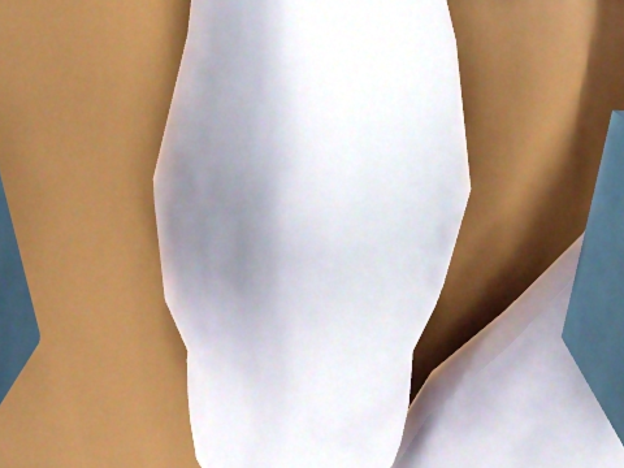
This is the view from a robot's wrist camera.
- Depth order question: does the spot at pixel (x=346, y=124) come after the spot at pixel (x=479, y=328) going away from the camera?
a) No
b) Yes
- a)
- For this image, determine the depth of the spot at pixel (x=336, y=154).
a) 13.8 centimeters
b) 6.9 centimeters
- b)
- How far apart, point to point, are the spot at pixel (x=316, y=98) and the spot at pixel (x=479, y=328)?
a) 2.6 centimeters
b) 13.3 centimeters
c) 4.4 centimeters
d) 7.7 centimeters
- d)
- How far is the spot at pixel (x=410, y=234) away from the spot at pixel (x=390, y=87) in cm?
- 1.8 centimeters
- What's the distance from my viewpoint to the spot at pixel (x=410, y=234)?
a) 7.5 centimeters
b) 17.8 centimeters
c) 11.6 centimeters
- a)
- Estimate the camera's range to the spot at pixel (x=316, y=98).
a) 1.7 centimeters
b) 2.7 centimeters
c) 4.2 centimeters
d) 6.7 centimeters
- d)
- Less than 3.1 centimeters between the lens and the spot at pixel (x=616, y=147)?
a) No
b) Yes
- a)
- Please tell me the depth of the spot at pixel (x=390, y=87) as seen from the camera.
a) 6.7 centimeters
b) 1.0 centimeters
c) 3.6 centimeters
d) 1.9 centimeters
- a)
